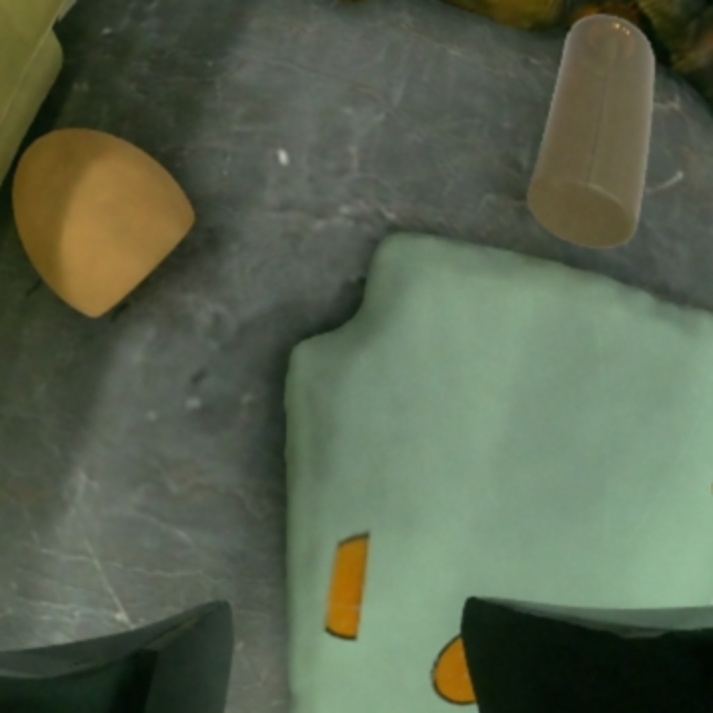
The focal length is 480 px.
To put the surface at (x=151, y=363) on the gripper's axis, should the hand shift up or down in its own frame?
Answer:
Move up.
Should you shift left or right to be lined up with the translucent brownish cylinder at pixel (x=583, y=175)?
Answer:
That's right.
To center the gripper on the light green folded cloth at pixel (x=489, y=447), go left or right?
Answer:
Should be right.
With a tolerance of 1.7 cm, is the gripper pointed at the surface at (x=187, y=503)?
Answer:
No.
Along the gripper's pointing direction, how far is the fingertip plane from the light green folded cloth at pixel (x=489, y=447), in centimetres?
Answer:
4.3 cm forward.
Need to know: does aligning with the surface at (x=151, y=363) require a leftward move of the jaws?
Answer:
Yes.
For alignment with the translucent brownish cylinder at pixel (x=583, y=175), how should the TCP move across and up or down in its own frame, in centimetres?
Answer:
It's 6.8 cm right and 8.9 cm up.
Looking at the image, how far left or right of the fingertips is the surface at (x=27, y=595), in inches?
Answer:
Probably 3.7 in left.
